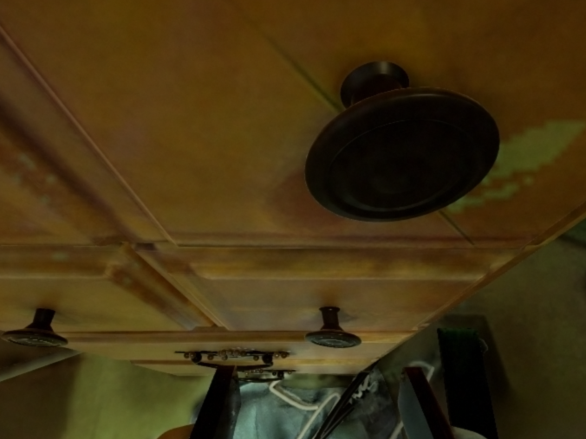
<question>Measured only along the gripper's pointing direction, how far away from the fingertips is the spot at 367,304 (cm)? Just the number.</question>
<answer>6.1</answer>
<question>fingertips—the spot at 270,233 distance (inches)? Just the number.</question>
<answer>2.4</answer>
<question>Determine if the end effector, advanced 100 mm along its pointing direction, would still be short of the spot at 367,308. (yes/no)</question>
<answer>No.</answer>
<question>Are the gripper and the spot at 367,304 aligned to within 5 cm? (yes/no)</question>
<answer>Yes.</answer>
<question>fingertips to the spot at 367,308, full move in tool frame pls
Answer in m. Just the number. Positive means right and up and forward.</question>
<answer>(+0.032, -0.013, +0.068)</answer>
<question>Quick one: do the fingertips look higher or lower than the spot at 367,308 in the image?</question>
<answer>Lower.</answer>
